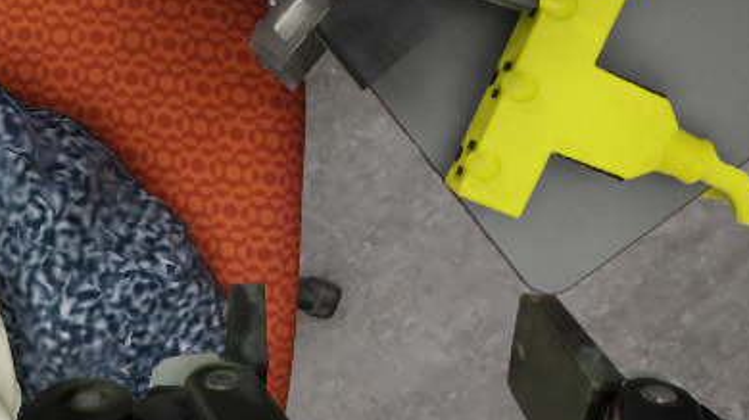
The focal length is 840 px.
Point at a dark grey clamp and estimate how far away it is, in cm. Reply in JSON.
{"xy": [304, 0], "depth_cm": 36.0}
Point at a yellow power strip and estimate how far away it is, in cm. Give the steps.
Location: (552, 48)
Edges: (494, 71), (708, 167)
Size in pixels = sqrt((708 - 494)^2 + (167 - 71)^2) = 235 px
Physical size ≈ 10.7 cm
Distance from the camera = focal length * physical size / size in pixels = 840 * 10.7 / 235 = 38.2 cm
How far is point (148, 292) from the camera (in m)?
0.604
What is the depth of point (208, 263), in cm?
66.9
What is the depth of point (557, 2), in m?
0.354
